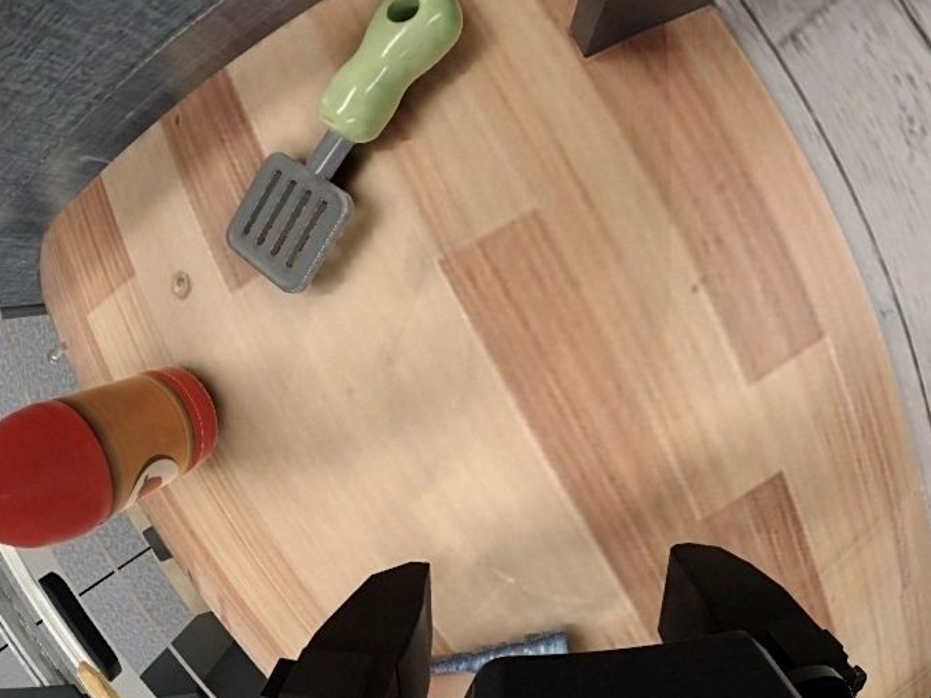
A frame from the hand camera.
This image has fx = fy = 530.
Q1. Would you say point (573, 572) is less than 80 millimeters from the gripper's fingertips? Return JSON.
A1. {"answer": true}

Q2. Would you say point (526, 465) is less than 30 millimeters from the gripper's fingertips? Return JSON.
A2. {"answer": false}

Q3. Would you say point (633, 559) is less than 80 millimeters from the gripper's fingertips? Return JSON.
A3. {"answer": true}

